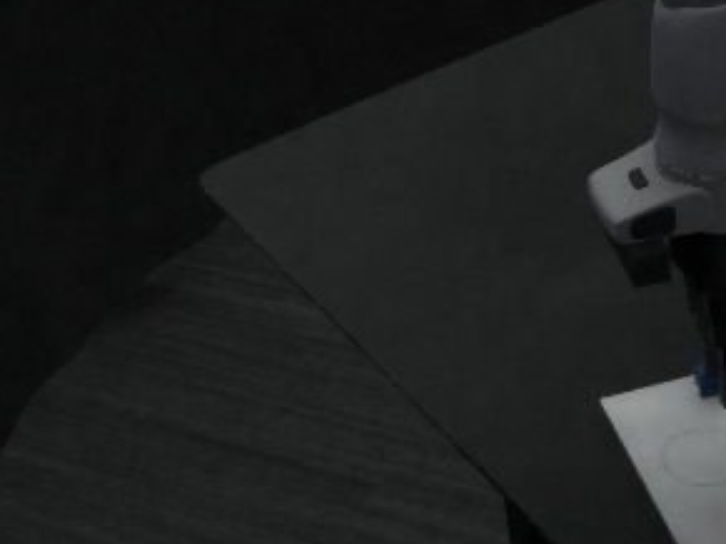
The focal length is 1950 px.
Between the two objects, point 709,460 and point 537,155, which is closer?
point 709,460

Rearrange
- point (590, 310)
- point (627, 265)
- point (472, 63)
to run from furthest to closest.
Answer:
point (472, 63) → point (590, 310) → point (627, 265)

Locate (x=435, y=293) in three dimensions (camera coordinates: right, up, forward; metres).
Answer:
(0.062, -0.018, 1.686)

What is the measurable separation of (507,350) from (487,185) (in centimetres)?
23.9

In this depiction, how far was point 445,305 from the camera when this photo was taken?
1.671 m

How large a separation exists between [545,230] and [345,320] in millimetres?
202

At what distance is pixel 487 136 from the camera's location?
6.132 ft

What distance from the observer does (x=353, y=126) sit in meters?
1.916

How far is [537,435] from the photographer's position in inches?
60.08

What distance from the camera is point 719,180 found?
1.291m

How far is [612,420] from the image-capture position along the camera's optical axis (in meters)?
1.519

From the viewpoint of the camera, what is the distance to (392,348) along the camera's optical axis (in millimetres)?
1635

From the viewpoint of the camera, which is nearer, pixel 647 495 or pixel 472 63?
pixel 647 495

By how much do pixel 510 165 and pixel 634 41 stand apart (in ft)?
0.777

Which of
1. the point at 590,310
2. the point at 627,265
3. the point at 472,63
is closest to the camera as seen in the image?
the point at 627,265

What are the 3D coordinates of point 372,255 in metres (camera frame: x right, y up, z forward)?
(0.009, 0.014, 1.742)

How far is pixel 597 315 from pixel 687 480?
216 millimetres

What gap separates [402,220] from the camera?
177.8 centimetres

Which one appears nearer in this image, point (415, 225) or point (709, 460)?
point (709, 460)

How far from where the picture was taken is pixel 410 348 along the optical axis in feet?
5.353

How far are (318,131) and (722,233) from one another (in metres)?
0.674

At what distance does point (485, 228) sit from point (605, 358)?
8.40 inches

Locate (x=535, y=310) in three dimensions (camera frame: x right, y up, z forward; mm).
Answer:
(144, -32, 1649)
